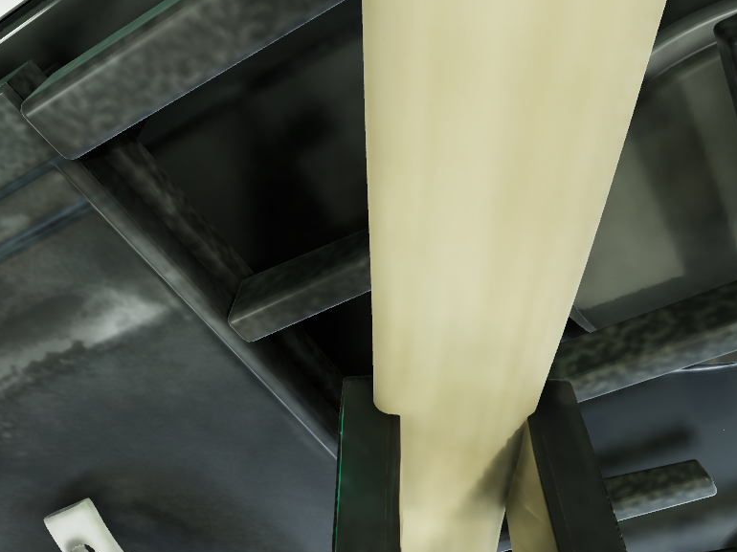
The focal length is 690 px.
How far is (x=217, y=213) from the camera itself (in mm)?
210

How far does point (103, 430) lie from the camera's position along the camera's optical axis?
8.00 inches

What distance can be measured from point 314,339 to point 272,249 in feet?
0.135

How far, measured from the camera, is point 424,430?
8.6 centimetres

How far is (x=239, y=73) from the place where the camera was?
17.2cm

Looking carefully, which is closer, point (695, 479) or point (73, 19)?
point (73, 19)

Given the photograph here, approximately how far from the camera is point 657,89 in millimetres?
162

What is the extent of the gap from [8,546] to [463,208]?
0.821 feet

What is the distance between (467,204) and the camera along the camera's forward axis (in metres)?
0.063

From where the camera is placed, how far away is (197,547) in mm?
243

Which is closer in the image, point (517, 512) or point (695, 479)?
point (517, 512)

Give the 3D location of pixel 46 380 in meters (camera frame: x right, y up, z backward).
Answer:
(-0.089, -0.029, -0.190)

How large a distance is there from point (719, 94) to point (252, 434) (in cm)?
15.3

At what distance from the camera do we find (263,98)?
0.186m

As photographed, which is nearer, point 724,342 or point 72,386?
point 724,342

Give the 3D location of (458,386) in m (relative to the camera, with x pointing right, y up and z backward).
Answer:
(0.011, -0.013, -0.080)

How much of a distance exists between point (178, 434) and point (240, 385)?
0.100 feet
